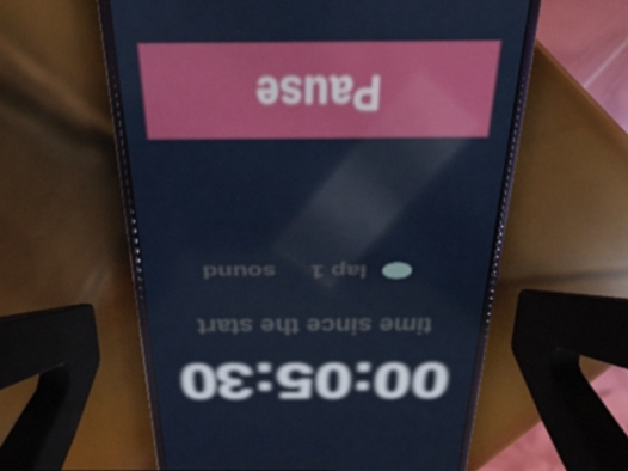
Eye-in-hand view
Input: How far into the scene is the black phone at pixel (333, 291), counting from the camera?
Output: Approx. 0.108 m.
Input: In this picture, how far from the camera is the point at (578, 408)?
Output: Approx. 0.091 m.
Input: Give me the depth of the point at (328, 311).
Output: Approx. 0.109 m.
